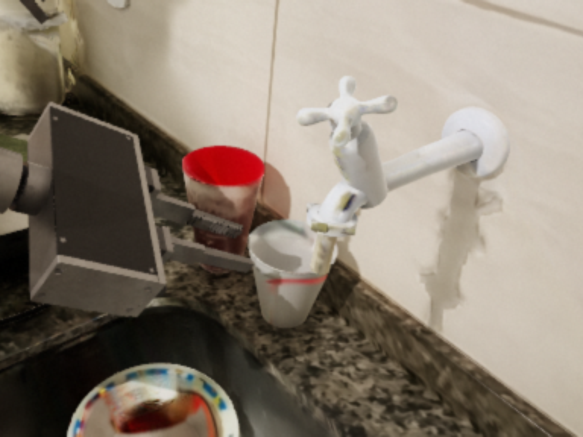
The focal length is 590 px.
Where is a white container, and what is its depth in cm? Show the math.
Position in the image: (53, 20)
Edge pixels: (19, 28), (66, 16)
Size in the image = √((66 − 19)² + (28 − 16)²) = 49 px
Physical size ≈ 7.7 cm
Distance from the camera = focal length × physical size ÷ size in the image = 590 × 7.7 ÷ 49 = 92.7 cm
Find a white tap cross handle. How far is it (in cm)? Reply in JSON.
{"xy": [348, 105], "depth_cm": 33.6}
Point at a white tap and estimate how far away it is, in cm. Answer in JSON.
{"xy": [479, 131], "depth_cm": 45.4}
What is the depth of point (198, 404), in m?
0.65
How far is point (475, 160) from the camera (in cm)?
46.7
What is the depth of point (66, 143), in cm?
44.1
